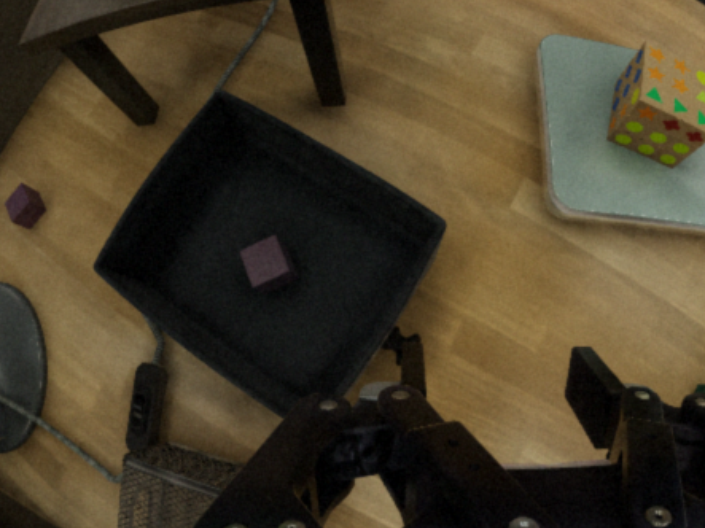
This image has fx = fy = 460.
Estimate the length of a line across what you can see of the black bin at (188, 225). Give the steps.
Physical size ≈ 13.3 cm
Edge pixels: (209, 367), (352, 160)
Size in pixels = √((352 − 209)² + (367 − 160)²) = 252 px
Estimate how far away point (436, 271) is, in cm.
30.2
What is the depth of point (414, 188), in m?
0.310
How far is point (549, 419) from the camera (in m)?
0.291
